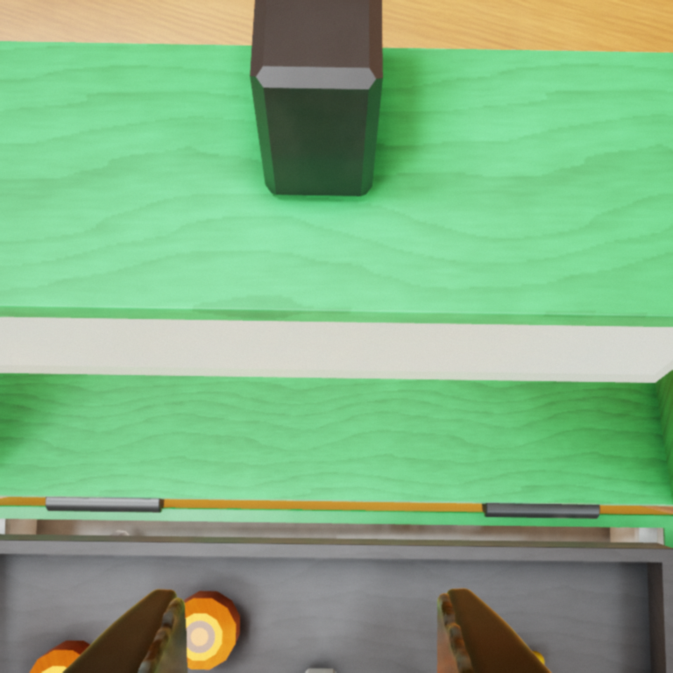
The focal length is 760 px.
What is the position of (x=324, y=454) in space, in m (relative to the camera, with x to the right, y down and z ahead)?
(-0.004, 0.037, 0.237)

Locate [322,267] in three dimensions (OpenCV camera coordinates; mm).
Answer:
(-2, -9, 97)

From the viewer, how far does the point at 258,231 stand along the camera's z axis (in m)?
0.099

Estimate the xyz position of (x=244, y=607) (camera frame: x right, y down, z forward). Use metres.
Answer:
(-0.028, 0.083, 0.234)

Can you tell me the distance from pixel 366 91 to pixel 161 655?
2.49 inches

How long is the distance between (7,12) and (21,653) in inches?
9.73

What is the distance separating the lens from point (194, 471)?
0.768 feet

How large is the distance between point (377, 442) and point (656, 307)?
0.491 feet

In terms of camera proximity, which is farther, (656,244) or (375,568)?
(375,568)

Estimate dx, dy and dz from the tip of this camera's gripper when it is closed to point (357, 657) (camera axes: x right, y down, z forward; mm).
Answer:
(10, 60, 134)

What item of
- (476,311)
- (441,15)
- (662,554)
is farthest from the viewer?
(441,15)

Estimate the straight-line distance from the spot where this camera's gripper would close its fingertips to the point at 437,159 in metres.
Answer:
0.064

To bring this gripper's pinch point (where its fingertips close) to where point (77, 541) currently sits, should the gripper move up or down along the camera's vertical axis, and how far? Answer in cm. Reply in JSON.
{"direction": "down", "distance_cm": 2.3}

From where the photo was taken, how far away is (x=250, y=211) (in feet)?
0.328

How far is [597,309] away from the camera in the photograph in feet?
0.313

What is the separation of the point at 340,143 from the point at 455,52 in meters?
0.033

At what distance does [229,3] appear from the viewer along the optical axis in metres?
0.315

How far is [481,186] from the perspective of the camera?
0.102 meters

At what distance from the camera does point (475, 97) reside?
10.7 centimetres

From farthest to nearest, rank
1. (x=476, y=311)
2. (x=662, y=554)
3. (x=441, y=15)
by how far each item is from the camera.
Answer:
(x=441, y=15) > (x=662, y=554) > (x=476, y=311)

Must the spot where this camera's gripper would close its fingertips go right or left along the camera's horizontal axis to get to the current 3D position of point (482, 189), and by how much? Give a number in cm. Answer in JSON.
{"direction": "right", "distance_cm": 2.3}

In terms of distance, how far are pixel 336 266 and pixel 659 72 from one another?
0.183 ft

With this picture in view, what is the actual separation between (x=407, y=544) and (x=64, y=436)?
111mm

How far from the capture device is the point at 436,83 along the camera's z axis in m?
0.108

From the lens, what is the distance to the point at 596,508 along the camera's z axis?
0.234m

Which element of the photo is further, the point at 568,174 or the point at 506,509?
the point at 506,509
